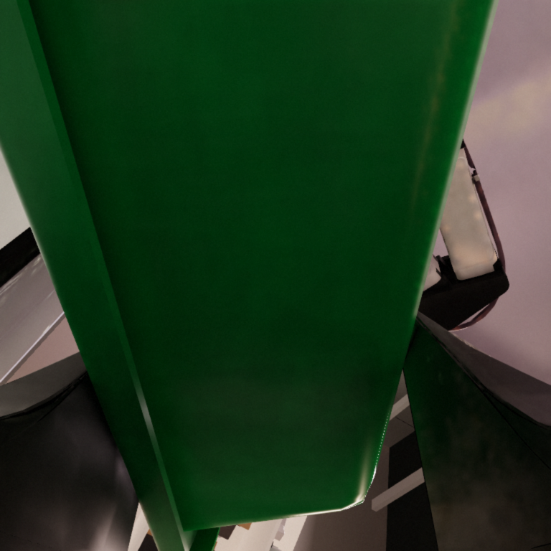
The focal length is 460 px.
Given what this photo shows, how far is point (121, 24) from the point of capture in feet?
0.20

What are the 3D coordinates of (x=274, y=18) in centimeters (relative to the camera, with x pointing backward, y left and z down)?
(-6.1, 0.0, -3.4)

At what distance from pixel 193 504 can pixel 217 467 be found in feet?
0.08

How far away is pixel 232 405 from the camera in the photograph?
4.46 inches

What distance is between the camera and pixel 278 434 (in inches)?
4.82

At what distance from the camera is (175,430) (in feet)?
0.39

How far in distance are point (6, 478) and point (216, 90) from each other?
0.07 m

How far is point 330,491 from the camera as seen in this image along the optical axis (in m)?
0.14

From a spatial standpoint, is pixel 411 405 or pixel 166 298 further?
pixel 411 405

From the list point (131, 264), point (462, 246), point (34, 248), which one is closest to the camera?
point (131, 264)

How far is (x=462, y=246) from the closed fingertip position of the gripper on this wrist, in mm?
506

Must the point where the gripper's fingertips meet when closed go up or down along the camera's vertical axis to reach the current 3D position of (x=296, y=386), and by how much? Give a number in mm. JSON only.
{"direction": "down", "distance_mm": 18}

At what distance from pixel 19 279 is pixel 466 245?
1.675 ft

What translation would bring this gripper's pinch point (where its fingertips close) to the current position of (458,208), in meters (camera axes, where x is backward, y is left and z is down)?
(-0.421, -0.223, -0.092)

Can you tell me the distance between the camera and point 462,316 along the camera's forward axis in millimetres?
614

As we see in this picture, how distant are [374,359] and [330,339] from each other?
0.01 metres

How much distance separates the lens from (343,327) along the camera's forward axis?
0.323 ft

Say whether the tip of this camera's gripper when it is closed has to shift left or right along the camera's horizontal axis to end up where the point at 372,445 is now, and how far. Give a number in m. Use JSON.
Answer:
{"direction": "right", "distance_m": 0.026}

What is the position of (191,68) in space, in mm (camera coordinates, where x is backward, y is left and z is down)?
(-64, 12, -29)

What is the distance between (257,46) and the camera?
63 mm

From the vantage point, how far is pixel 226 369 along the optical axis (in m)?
0.10

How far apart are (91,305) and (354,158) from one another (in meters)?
0.05

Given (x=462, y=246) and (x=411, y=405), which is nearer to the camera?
(x=411, y=405)

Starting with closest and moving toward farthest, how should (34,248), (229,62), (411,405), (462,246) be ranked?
(229,62) < (411,405) < (34,248) < (462,246)

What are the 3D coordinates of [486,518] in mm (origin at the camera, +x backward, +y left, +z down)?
(-80, -37, 43)
